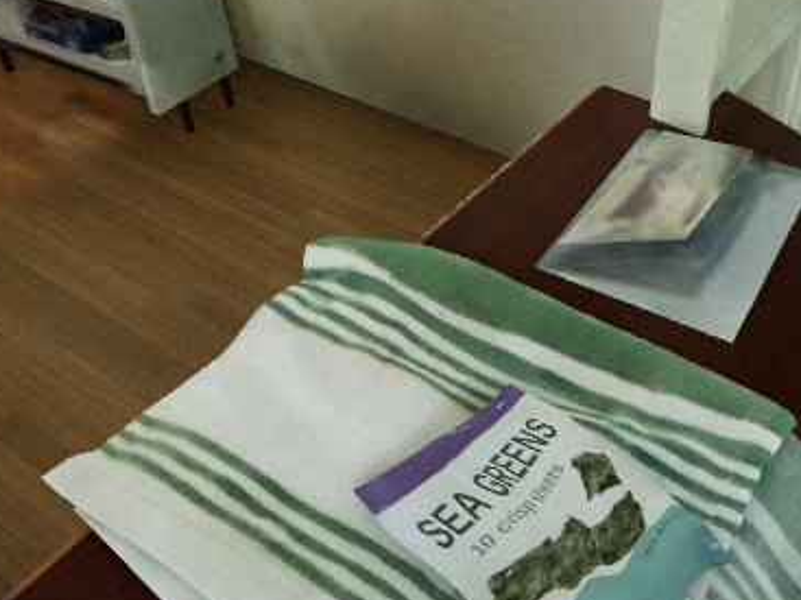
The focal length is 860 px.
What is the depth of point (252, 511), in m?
0.39
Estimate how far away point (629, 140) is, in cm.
63.6
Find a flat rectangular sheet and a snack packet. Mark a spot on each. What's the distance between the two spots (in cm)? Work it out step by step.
Flat rectangular sheet: pixel (684, 236), depth: about 54.9 cm
Snack packet: pixel (590, 592), depth: about 31.3 cm
Difference across the image: about 15.3 cm
Depth difference = 54.9 - 31.3 = 23.6 cm
Distance = sqrt(difference across the image^2 + depth difference^2) = sqrt(15.3^2 + 23.6^2) = 28.1 cm
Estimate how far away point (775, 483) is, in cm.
40.9
